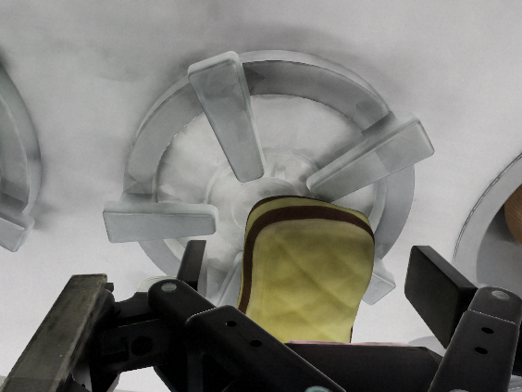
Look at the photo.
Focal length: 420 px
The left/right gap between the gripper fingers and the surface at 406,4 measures 3 centimetres right.
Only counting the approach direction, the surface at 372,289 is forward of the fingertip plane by 2 centimetres.
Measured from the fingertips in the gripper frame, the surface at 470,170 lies 8 centimetres right, 3 centimetres up and 3 centimetres forward.
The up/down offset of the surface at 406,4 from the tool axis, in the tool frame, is 9 centimetres up.
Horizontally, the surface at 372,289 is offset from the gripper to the right.
